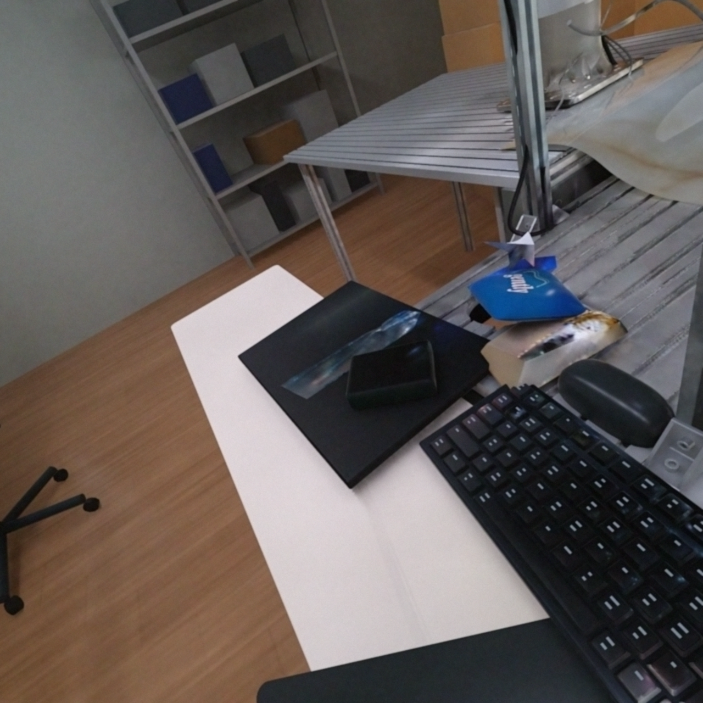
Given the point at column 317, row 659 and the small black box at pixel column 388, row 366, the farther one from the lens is the small black box at pixel column 388, row 366.
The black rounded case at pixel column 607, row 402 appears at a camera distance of 357 millimetres.
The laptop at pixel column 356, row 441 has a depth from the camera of 440 millimetres.
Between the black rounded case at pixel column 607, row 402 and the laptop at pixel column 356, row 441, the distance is 234 millimetres.
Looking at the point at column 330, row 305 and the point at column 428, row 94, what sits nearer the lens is the point at column 330, row 305.
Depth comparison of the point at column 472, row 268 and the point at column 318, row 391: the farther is the point at column 472, row 268.
